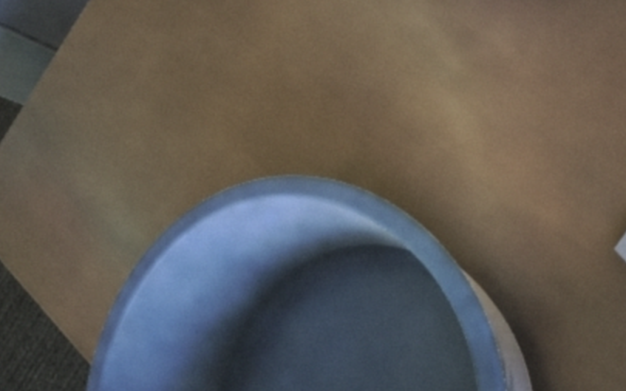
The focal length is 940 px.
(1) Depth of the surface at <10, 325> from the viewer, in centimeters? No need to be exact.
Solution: Approx. 158 centimeters.
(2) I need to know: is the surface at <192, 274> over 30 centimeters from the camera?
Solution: Yes.
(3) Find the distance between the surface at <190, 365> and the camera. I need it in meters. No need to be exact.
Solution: Approx. 0.38 meters.
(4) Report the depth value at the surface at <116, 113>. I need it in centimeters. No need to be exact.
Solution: Approx. 47 centimeters.
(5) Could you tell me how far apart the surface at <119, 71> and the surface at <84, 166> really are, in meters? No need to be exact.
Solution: Approx. 0.05 meters.
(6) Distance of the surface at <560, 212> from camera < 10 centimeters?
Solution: No.
